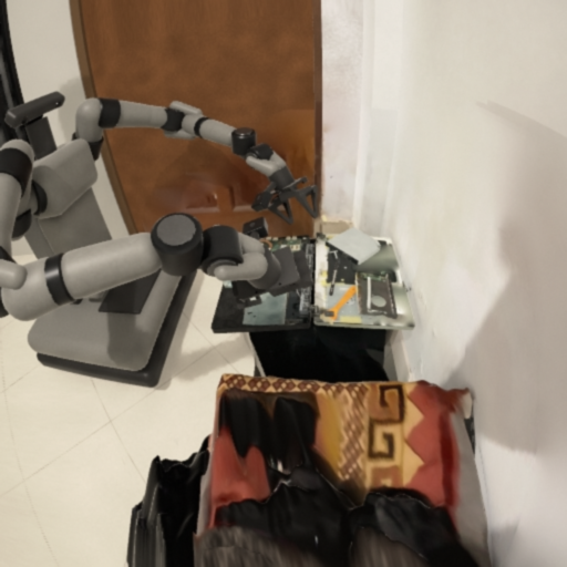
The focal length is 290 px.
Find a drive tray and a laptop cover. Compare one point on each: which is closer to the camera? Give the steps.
Drive tray: at (370, 288), depth: about 69.4 cm
Laptop cover: at (379, 264), depth: about 79.1 cm
Comparison: 69.4 < 79.1
Answer: drive tray
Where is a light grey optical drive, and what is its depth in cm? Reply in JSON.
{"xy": [357, 251], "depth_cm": 80.9}
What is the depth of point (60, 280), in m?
0.27
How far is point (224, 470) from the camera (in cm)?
36.2
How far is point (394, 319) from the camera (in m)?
0.65
